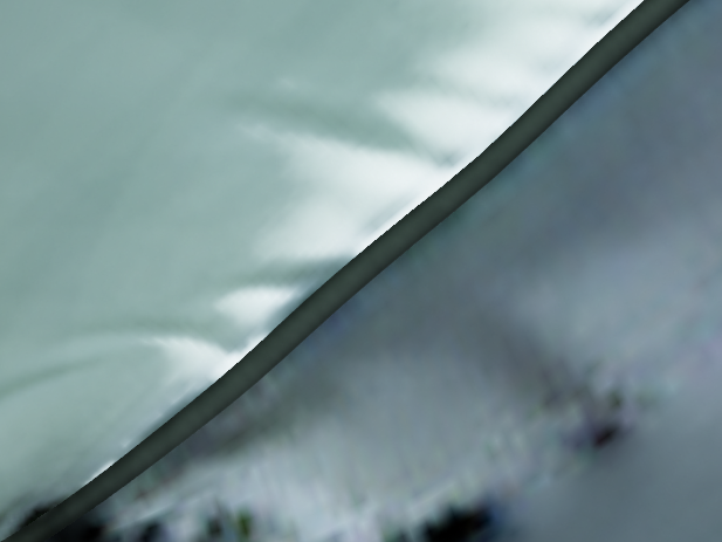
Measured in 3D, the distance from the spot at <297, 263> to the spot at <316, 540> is 5.4 cm.
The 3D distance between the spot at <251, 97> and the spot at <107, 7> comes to 4.5 cm.
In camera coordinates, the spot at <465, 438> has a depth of 24.2 cm.
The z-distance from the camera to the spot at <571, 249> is 23.9 cm.
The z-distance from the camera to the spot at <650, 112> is 23.5 cm.
